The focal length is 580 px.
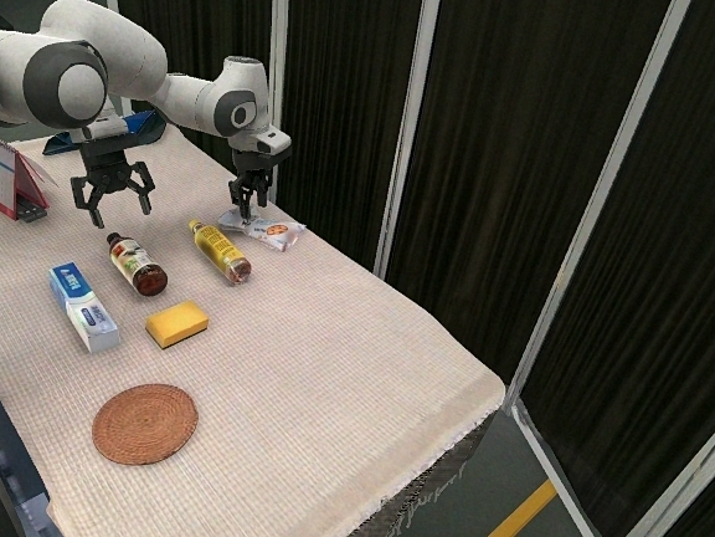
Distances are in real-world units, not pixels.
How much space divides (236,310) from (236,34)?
1.09 metres

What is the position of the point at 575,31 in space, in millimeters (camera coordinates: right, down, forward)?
(496, -538, 1306)

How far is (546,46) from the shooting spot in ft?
4.43

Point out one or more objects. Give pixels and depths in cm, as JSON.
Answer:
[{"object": "white snack bag", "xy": [260, 229], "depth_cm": 134.0}, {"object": "brown woven round coaster", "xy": [148, 423], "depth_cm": 91.4}, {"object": "yellow sponge", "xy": [174, 322], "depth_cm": 106.3}, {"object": "dark brown bottle", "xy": [154, 277], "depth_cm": 112.4}]

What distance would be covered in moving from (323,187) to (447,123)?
0.56 meters

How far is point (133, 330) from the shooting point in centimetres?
107.7

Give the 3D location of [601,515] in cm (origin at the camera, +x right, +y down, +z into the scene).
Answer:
(64.6, 65.2, 151.7)

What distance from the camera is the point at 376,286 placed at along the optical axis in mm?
1256

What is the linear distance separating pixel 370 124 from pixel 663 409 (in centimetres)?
108.5

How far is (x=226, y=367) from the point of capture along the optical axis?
1030 mm

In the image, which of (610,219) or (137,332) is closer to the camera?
(137,332)

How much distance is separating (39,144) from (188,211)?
52.4 cm

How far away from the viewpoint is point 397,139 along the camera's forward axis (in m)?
1.68

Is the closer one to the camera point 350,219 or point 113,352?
point 113,352

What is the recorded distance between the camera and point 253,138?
1.18m

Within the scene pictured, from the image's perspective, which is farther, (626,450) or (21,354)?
(626,450)

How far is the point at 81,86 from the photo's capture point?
2.338ft

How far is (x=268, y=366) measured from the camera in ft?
3.42
